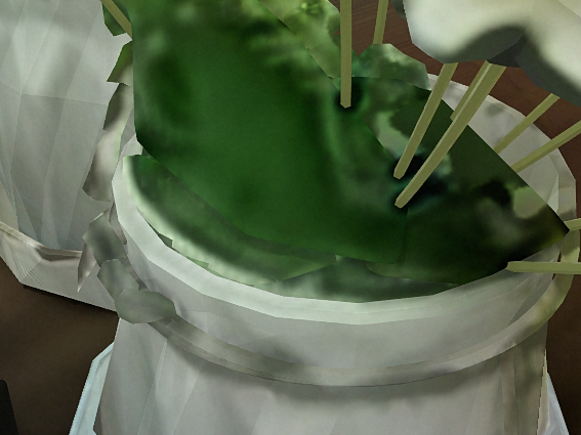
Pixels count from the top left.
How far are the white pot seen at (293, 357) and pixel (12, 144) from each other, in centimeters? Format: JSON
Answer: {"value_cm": 13.0}
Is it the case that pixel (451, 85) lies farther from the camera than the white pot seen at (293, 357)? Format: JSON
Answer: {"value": true}
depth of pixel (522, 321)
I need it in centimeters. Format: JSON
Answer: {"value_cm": 11.1}
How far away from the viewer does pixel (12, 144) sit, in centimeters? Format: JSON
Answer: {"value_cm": 20.7}
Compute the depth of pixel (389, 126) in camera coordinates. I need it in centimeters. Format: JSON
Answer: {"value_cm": 11.5}
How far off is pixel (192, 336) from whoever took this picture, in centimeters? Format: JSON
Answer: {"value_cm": 10.9}
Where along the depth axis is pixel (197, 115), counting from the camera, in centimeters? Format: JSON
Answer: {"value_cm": 11.6}
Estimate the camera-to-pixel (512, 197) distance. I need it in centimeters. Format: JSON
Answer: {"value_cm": 10.9}
